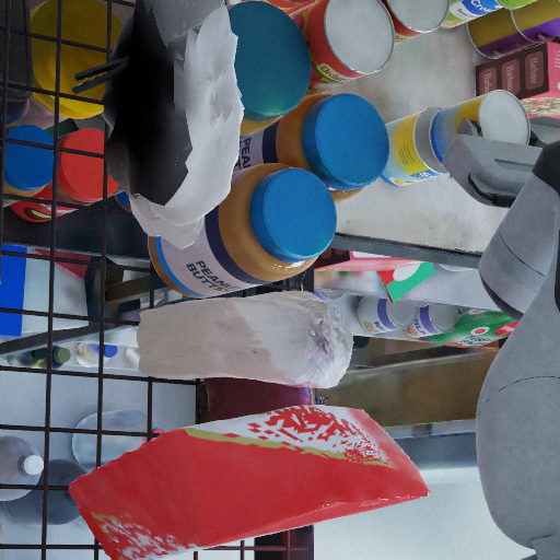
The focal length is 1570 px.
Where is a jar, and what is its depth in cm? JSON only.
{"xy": [277, 206], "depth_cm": 143.8}
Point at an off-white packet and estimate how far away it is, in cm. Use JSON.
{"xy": [194, 334], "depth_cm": 146.8}
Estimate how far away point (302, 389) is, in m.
1.58
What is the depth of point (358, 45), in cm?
148.2
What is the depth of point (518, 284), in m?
1.44
